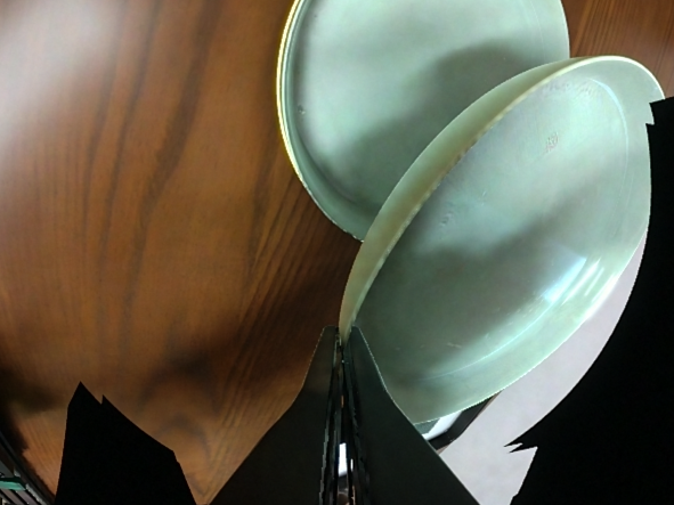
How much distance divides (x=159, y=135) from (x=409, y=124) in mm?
122

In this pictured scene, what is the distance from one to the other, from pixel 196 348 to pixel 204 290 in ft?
0.165

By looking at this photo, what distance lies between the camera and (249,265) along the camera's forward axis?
19.8 cm

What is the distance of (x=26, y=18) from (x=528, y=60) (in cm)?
26.5

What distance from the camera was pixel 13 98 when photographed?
9.5 centimetres

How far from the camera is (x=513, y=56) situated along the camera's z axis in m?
0.172

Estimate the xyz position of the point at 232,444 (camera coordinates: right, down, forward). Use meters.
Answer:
(-0.104, 0.190, 0.308)

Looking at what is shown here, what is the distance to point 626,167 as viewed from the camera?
0.133m

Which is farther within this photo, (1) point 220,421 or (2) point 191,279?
(1) point 220,421

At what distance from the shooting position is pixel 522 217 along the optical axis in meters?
0.122

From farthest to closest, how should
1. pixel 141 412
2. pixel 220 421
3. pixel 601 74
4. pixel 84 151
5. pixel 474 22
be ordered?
pixel 220 421 > pixel 141 412 > pixel 474 22 > pixel 84 151 > pixel 601 74

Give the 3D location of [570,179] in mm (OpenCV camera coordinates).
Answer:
(95, -29, 121)

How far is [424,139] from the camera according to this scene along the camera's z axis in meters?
0.182

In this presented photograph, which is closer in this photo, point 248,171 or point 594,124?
point 594,124

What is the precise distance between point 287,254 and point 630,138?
0.632 feet

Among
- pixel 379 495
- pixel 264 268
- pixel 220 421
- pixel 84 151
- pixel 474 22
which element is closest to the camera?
pixel 379 495

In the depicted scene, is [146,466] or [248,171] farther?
[248,171]

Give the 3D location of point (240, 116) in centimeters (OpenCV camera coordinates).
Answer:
(-4.4, -6.1, 14.9)

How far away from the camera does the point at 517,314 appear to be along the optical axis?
0.569ft

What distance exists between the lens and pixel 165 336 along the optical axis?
0.661 ft

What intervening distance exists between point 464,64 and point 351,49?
68 mm

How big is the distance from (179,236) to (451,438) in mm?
515

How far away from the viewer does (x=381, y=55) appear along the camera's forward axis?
0.145 meters
